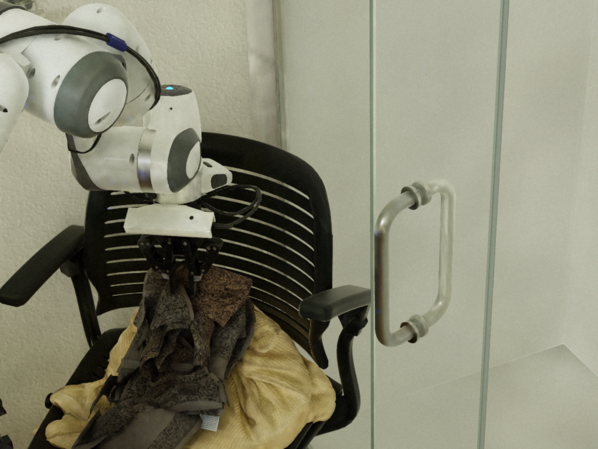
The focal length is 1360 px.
In the real scene, the surface at column 116, row 369 and the black chair at column 353, row 314 are separated by 0.45 metres, point to point.
In the depth comparison of the black chair at column 353, row 314 and the surface at column 33, row 389, the closer one is the black chair at column 353, row 314.
The surface at column 116, row 369 lies at roughly 2.39 metres from the camera.
A string stretched from the surface at column 82, row 89 to the surface at column 262, row 438 would measure 0.84 metres.
Of the surface at column 82, row 89 and the surface at column 178, row 269, the one nearer the lens is the surface at column 82, row 89.
From the lens, the surface at column 47, row 186 is about 2.44 metres away.
The camera is separated from the surface at column 262, row 438 by 2.20 metres.
The surface at column 319, row 210 sits 2.19 metres from the camera.
